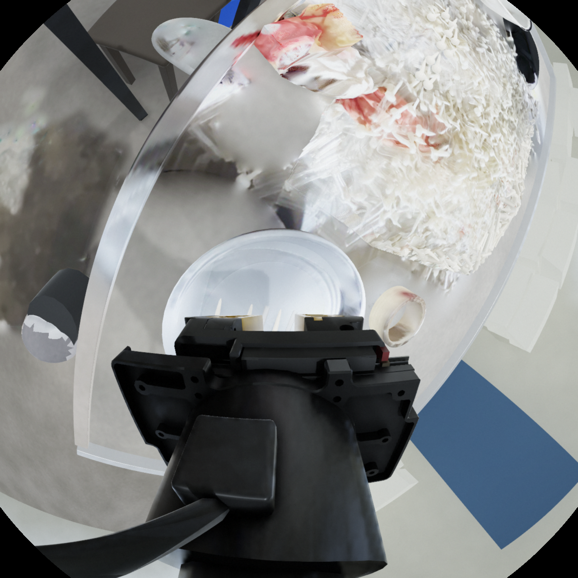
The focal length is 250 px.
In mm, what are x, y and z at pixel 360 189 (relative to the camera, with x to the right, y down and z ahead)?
(89, -123, 284)

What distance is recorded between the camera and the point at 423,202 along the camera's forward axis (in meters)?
0.30

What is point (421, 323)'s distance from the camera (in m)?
0.39

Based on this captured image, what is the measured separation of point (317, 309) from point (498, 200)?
0.42 metres

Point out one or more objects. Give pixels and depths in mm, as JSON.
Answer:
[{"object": "white cloth", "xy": [347, 76], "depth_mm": 198}, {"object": "cream tape roll", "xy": [382, 306], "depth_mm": 369}, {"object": "red cloth", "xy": [391, 120], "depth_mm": 253}]

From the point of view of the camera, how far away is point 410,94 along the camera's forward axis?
0.24m

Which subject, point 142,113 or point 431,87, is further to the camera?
point 142,113

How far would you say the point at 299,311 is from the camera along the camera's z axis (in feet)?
1.10

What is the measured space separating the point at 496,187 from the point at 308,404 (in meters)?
0.52

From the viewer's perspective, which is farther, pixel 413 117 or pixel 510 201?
pixel 510 201

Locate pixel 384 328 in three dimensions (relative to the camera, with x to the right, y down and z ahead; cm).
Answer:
(14.6, 5.9, 35.7)

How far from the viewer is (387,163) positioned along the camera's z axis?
0.28 meters

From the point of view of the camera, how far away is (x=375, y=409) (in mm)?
72

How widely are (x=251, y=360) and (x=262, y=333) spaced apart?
0.01 metres

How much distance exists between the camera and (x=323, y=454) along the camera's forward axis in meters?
0.04

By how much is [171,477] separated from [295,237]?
0.23m

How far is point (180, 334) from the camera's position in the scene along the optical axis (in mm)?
79

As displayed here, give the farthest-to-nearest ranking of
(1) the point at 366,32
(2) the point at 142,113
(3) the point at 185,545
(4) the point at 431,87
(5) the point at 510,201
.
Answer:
(2) the point at 142,113 > (5) the point at 510,201 > (4) the point at 431,87 > (1) the point at 366,32 > (3) the point at 185,545
